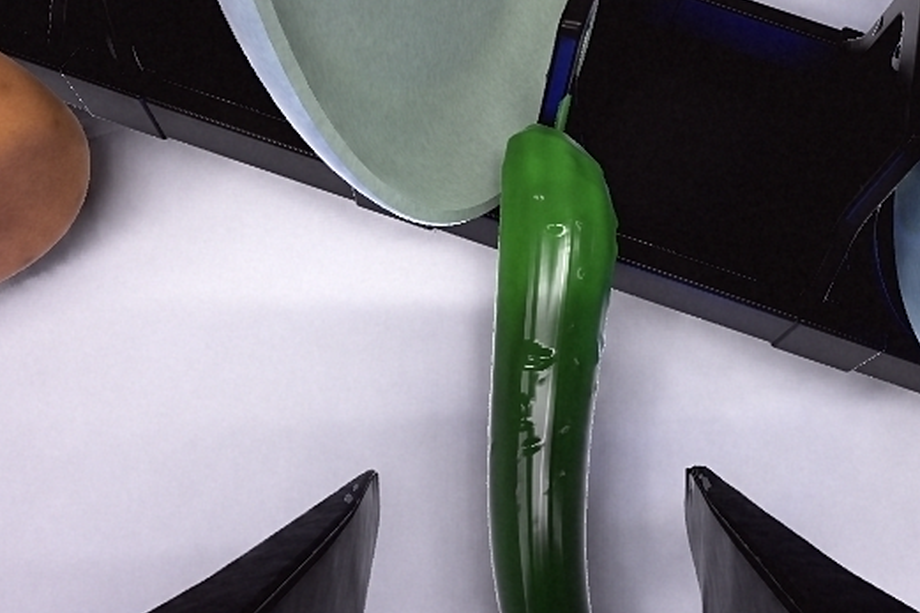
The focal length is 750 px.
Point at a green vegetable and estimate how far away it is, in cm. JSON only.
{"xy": [567, 216], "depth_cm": 18.5}
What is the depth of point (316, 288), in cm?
22.1
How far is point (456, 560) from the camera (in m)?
0.191
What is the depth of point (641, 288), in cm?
22.4
